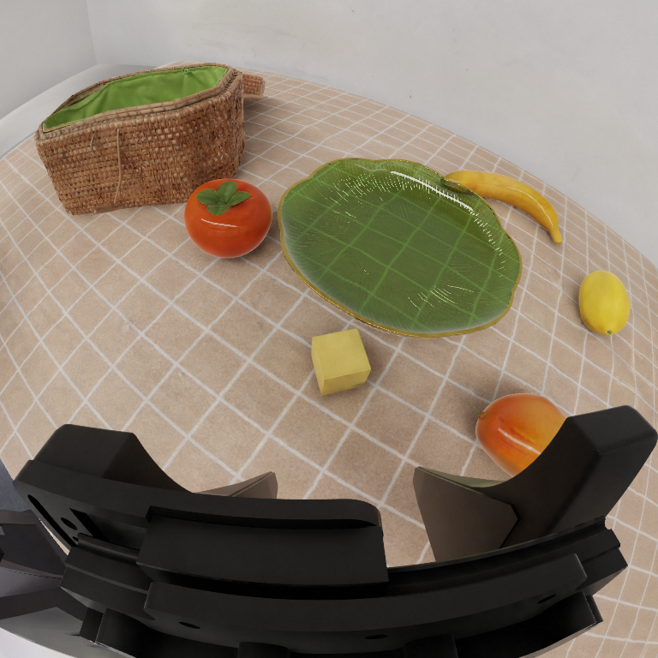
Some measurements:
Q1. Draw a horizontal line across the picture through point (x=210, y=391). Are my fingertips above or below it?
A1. Below.

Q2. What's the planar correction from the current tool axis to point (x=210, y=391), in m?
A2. Left: 0.101 metres, then down: 0.019 metres.

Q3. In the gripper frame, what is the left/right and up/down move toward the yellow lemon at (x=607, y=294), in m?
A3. Right: 0.293 metres, then up: 0.037 metres.

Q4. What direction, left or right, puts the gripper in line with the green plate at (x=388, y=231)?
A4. Right.

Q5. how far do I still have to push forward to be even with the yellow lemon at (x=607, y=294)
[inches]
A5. 6.3 inches.

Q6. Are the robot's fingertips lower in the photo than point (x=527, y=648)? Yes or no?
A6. No.

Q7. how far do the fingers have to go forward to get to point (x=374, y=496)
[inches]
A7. 1.6 inches.

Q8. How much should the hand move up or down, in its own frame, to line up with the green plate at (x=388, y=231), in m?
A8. Up: 0.072 metres.

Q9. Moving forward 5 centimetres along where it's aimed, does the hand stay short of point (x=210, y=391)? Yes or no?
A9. Yes.

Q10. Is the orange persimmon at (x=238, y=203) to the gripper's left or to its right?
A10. Left.

